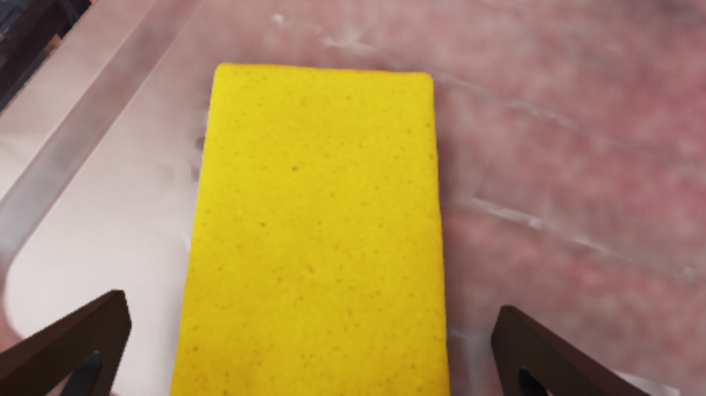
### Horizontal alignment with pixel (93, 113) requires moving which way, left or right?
Left.

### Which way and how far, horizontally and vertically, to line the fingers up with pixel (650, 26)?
136 mm to the right, 62 mm up.

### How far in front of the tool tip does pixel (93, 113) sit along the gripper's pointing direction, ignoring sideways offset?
Around 56 mm.

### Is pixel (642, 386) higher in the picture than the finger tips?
No.

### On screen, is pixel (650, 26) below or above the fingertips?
Above.

